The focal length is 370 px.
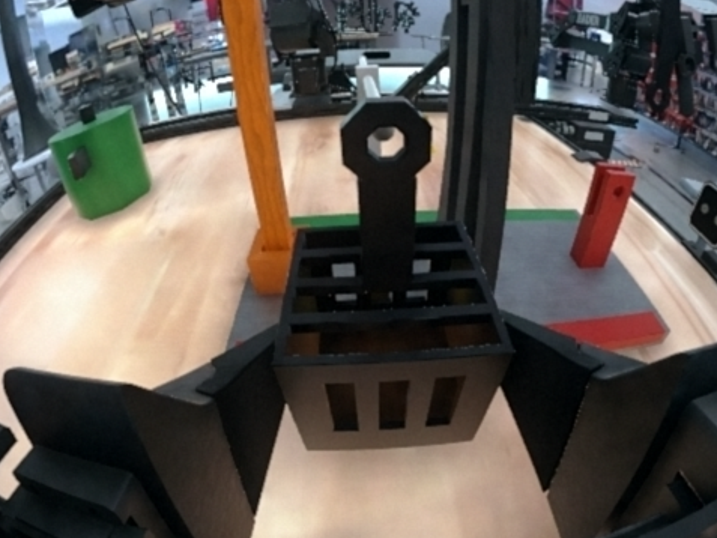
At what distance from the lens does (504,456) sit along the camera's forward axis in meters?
0.137

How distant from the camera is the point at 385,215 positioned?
88 mm

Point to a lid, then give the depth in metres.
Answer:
(87,113), 0.300 metres

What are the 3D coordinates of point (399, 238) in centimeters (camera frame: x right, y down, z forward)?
(1.0, -0.8, 9.2)

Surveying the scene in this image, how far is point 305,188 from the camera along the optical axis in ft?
1.126

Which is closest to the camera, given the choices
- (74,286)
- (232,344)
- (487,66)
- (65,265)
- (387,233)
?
(387,233)

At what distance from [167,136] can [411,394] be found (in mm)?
618

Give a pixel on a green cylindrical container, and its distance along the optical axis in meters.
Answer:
(113, 151), 0.311 meters

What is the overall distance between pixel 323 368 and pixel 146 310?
7.55 inches

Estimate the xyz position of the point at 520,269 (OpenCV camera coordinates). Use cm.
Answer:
(10.1, 0.0, 21.4)

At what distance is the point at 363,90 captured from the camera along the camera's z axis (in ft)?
0.490

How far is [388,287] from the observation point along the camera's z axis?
0.103m

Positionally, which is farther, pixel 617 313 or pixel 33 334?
pixel 33 334

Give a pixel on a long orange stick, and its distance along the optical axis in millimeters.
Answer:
(247, 84), 143 millimeters

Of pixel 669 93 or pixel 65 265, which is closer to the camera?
pixel 669 93

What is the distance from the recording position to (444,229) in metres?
0.125

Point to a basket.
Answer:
(414, 346)

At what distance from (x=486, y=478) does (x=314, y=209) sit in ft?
0.799

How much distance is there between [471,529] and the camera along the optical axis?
0.114m

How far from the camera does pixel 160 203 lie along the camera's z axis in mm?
345

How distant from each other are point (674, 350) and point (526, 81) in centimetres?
51.4
